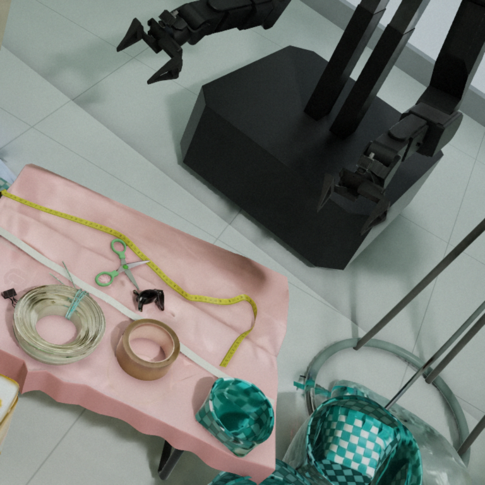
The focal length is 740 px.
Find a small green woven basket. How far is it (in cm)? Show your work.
Pixel: (242, 414)
Edge pixels: (210, 389), (266, 439)
Size in the image = √((266 - 210)² + (439 - 389)²) = 75 px
Physical size ≈ 12.0 cm
Distance from the camera = focal length · physical size / size in the image = 740 · 12.0 / 75 = 118.4 cm
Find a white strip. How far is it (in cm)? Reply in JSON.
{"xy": [18, 242], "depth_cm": 133.3}
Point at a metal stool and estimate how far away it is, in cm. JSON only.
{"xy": [315, 365], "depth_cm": 177.4}
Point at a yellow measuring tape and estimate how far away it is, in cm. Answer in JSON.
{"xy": [161, 273], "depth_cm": 140.9}
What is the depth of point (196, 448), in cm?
122.5
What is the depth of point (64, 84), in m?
2.225
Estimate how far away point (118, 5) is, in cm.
265.9
